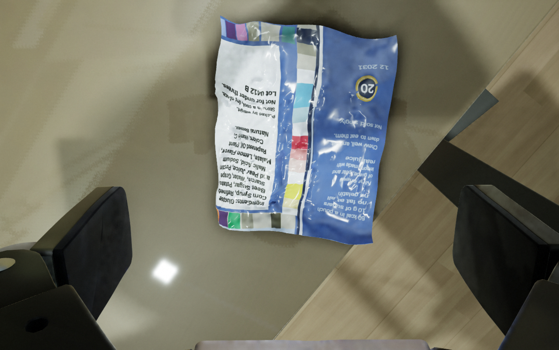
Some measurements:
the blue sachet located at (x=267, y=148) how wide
63 mm
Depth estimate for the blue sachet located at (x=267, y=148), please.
165 mm
